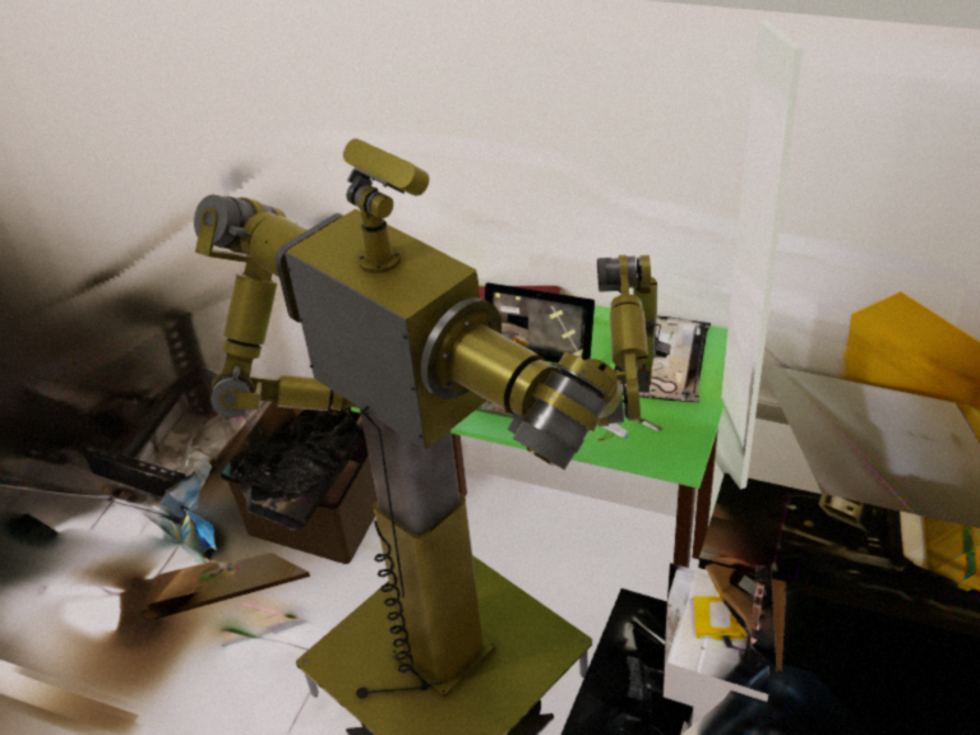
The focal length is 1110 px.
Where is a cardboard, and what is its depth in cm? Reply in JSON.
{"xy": [231, 579], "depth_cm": 312.0}
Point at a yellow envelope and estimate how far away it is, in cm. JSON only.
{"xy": [707, 618], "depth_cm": 235.9}
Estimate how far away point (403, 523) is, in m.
2.198
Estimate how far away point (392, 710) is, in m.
2.488
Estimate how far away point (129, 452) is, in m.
3.451
